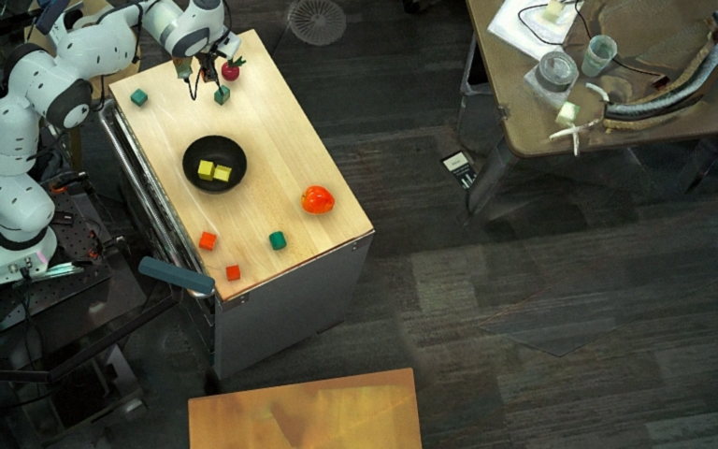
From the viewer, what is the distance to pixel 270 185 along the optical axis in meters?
2.850

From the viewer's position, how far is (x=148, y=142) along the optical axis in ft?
9.369

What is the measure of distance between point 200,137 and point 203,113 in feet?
0.431

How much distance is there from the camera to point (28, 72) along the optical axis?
2264 mm

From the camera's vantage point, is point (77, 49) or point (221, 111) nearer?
point (77, 49)

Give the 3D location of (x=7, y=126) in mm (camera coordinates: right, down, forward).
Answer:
(-756, -210, 2261)

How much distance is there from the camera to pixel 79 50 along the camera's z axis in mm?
2265

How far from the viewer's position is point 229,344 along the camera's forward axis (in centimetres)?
306.8

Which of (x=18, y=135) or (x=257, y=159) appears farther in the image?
(x=257, y=159)

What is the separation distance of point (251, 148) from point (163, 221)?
0.324 m

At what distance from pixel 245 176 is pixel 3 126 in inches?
29.50

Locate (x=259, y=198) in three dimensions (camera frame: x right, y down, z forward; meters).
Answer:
(-0.267, -0.069, 2.829)

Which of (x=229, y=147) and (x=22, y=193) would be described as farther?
(x=229, y=147)

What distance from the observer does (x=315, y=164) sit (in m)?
2.894

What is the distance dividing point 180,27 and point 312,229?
64.0 centimetres

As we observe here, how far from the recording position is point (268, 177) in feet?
9.381

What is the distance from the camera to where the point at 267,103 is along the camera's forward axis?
2.954 meters
